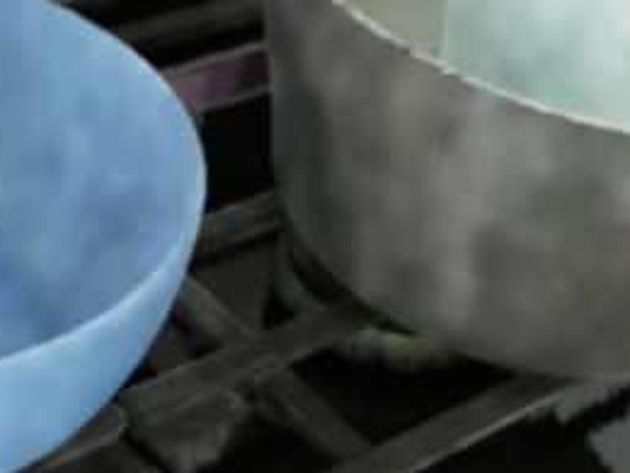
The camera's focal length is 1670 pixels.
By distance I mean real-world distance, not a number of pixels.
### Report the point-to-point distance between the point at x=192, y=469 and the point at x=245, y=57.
Somewhere around 223 millimetres.

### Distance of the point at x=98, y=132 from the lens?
The depth is 451 millimetres.

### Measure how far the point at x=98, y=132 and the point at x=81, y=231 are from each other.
About 27 millimetres, straight-line.

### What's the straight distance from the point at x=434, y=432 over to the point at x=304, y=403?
The distance is about 36 millimetres.

